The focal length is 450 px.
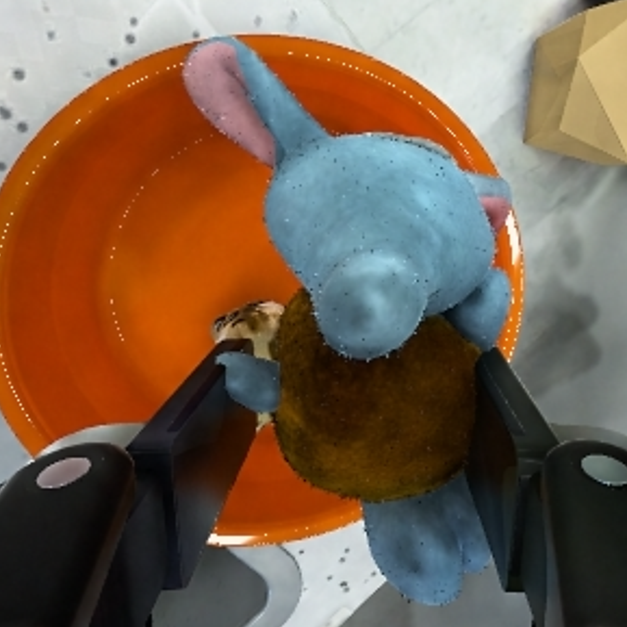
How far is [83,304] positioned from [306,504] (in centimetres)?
10.4

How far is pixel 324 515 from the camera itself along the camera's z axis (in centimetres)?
16.7

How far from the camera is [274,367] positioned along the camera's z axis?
0.272 feet

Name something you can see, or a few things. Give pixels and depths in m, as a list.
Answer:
- plush toy (367, 209): 0.058 m
- tan faceted block (615, 111): 0.544 m

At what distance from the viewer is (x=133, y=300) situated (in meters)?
0.177

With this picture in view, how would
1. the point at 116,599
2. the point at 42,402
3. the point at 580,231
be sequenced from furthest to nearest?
1. the point at 580,231
2. the point at 42,402
3. the point at 116,599

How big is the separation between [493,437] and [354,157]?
46 millimetres

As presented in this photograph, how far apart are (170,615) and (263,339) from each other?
20.0cm

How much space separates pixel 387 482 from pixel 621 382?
104.2 centimetres

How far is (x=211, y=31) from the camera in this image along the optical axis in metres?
0.151

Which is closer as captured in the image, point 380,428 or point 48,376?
point 380,428

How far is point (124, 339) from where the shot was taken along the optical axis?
0.181m

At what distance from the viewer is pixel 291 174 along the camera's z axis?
6.7 cm

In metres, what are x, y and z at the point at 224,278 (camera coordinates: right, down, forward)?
(-0.032, -0.015, 0.176)

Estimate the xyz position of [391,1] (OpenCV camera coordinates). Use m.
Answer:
(0.124, -0.493, 0.634)

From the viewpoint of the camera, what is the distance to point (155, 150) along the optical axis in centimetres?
15.6

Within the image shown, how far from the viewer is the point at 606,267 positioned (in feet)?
2.642

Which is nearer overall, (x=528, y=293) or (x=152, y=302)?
(x=152, y=302)
